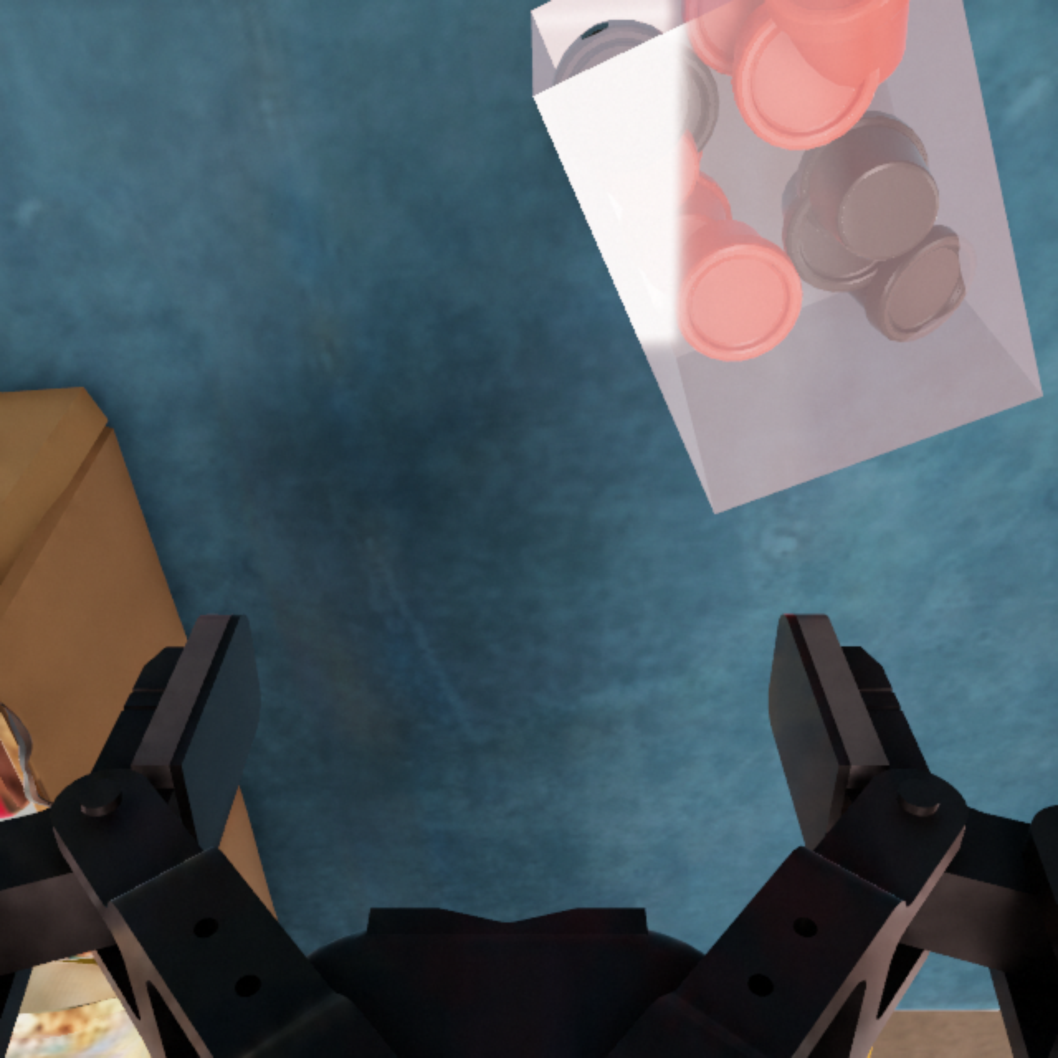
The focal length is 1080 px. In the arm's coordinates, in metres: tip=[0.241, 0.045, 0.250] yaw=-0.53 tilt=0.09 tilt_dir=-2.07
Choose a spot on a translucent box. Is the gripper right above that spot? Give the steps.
Translucent box: at (784, 182)
Going straight down, the gripper lands at: (519, 264)
Gap right in the picture ≈ 0.054 m
Gap up in the picture ≈ 0.052 m
Picture right, in the arm's axes = (cos(yaw), sin(yaw)) = (cos(-0.53), sin(-0.53)) = (0.863, -0.506)
Picture up, in the arm's axes = (-sin(yaw), cos(yaw)) = (0.506, 0.863)
Move = gap right · picture right + gap up · picture up = 0.054 · (0.863, -0.506) + 0.052 · (0.506, 0.863) = (0.073, 0.018) m
New position = tip + move = (0.241, 0.045) + (0.073, 0.018) = (0.314, 0.063) m
Distance to move = √(0.073² + 0.018²) = 0.075 m
Lined up (within 0.02 m)? 0.075 ≥ 0.02, so no
